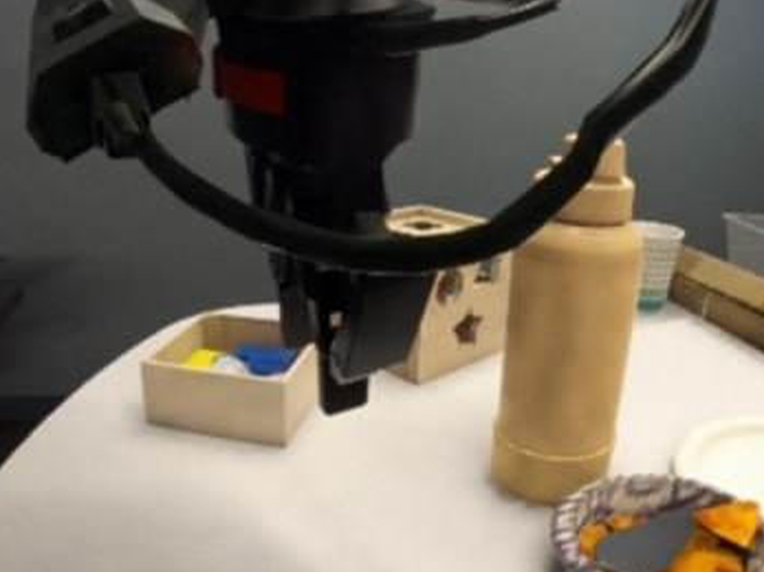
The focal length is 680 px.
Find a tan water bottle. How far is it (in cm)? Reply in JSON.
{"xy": [558, 357], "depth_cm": 42.4}
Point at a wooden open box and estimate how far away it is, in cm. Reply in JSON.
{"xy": [168, 383], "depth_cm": 54.4}
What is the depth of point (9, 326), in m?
1.85
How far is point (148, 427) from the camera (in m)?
0.56
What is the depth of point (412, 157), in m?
1.93
